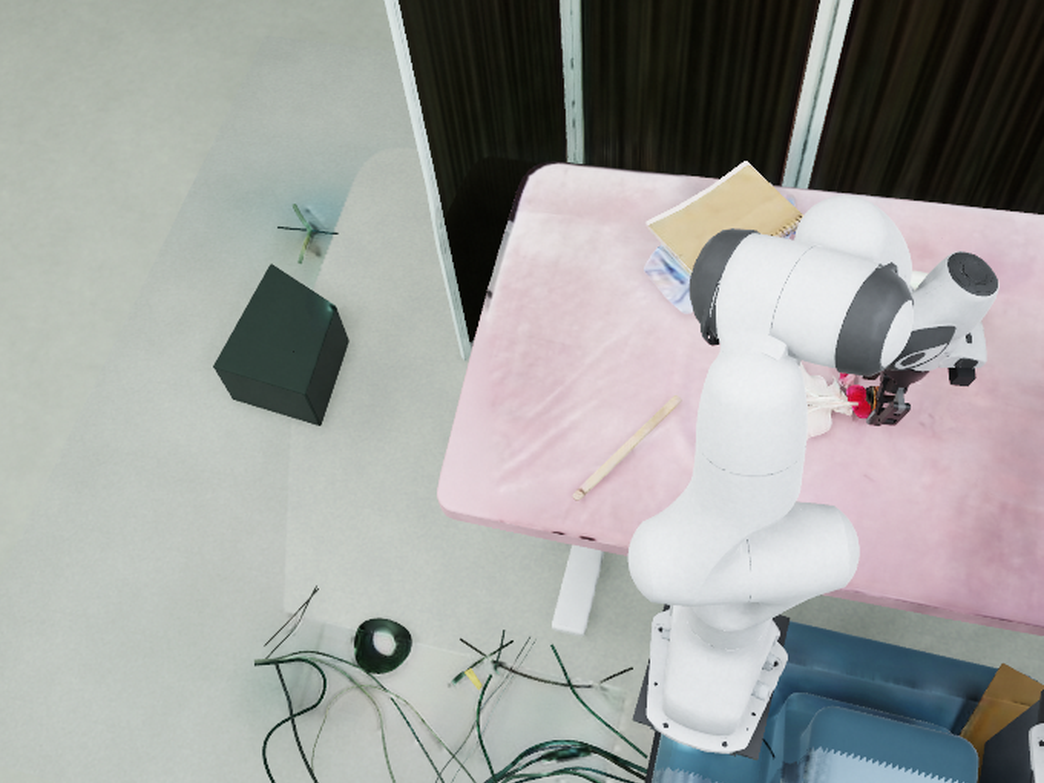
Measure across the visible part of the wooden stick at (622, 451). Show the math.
Physical span ≈ 23.7 cm
Edges: (574, 499), (679, 396)
Span in the image = √((679 - 574)² + (499 - 396)²) = 147 px
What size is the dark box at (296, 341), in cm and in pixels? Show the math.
Physical span ≈ 29.9 cm
Edges: (260, 407), (321, 297)
Span in the image = √((321 - 260)² + (407 - 297)²) = 126 px
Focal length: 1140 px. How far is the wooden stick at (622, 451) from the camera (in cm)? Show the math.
Distance = focal length × physical span / span in the image = 1140 × 23.7 / 147 = 183.8 cm
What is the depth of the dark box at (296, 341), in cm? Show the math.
Distance = focal length × physical span / span in the image = 1140 × 29.9 / 126 = 270.5 cm
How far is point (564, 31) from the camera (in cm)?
249.7
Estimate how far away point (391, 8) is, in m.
1.793
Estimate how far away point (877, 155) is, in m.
2.418
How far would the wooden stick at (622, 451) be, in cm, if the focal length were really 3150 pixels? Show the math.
Distance = focal length × physical span / span in the image = 3150 × 23.7 / 147 = 507.9 cm
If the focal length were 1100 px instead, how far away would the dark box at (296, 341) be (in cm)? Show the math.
Distance = focal length × physical span / span in the image = 1100 × 29.9 / 126 = 261.0 cm
